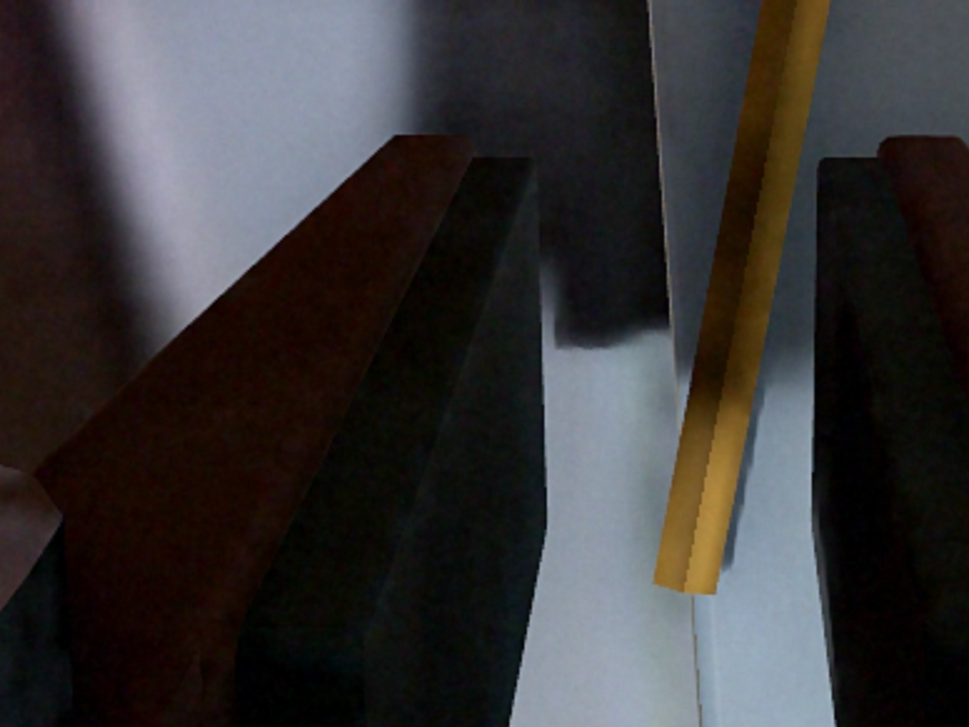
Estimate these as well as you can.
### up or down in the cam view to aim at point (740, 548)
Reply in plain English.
Down, in its own frame.

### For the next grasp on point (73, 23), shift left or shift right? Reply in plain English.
The answer is left.

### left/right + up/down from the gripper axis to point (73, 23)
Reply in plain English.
It's 3.7cm to the left and 1.2cm up in the gripper's frame.

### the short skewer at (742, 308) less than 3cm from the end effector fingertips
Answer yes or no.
Yes.

